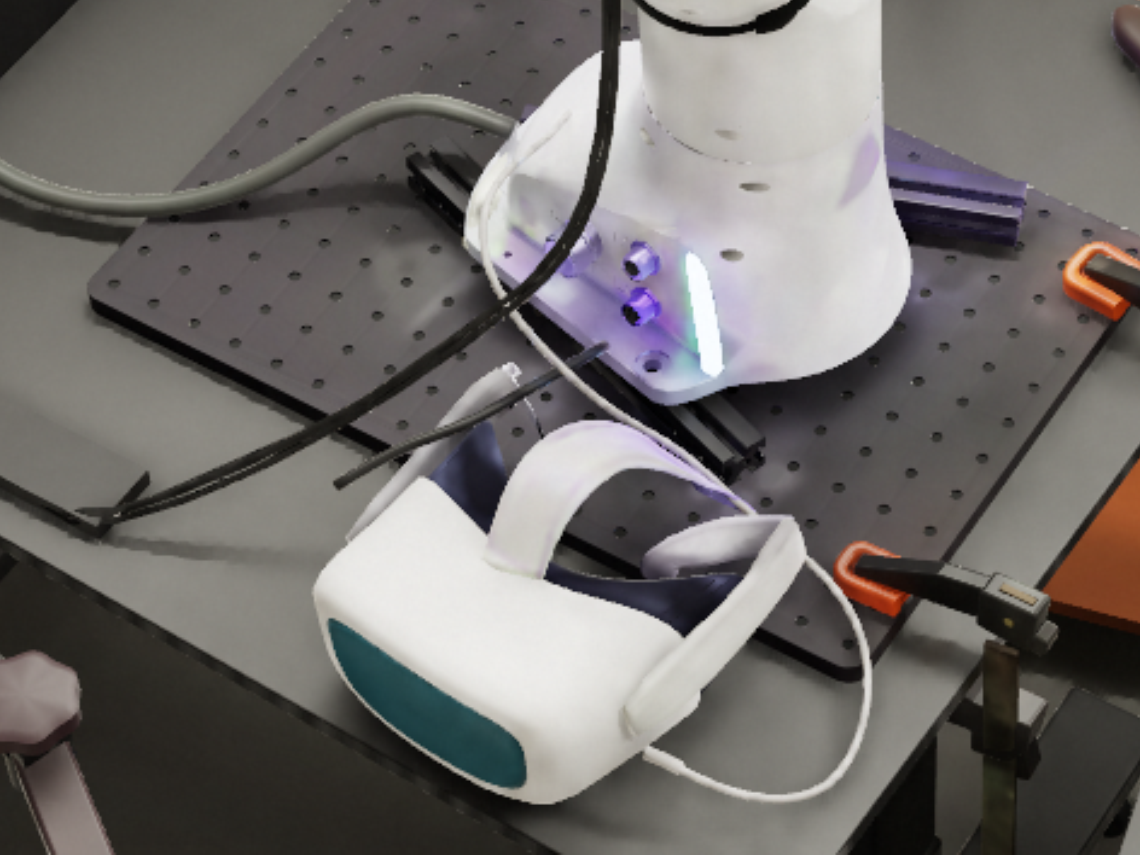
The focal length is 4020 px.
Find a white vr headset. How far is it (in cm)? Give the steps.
Location: (421, 621)
Opposite edges: (396, 473), (697, 705)
Apparent size = sqrt((697 - 396)^2 + (705 - 473)^2) = 380 px
Actual size: about 18.0 cm
Distance = focal length * actual size / apparent size = 4020 * 18.0 / 380 = 190.4 cm
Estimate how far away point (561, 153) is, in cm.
193.2
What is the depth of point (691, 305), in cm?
191.2
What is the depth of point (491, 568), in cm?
180.7
